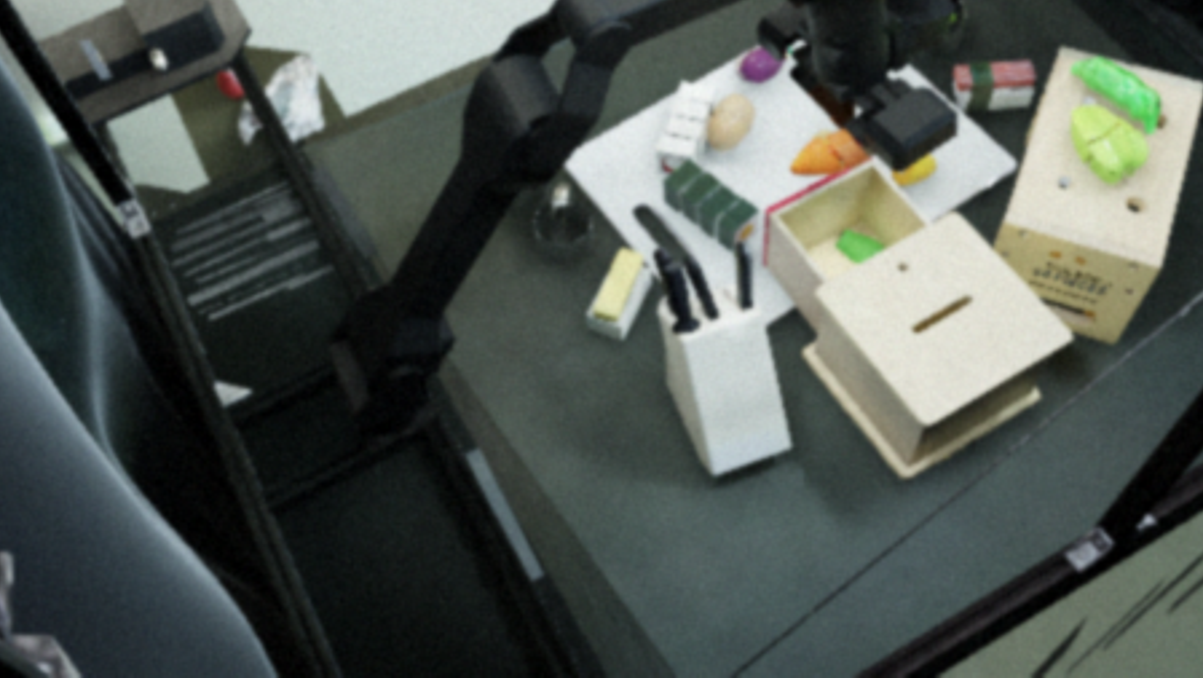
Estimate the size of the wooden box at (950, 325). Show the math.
Physical span: about 18.3 cm
Edge pixels: (847, 409), (1014, 275)
Span in the image = sqrt((1014 - 847)^2 + (409 - 275)^2) = 214 px
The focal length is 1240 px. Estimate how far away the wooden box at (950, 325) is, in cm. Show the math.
Distance from the camera = focal length * physical span / span in the image = 1240 * 18.3 / 214 = 106.0 cm
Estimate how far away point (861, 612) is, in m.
1.011
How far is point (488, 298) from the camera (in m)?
1.195
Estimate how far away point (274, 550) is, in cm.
106.5
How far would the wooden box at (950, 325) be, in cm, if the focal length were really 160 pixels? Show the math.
Distance from the camera = focal length * physical span / span in the image = 160 * 18.3 / 214 = 13.7 cm
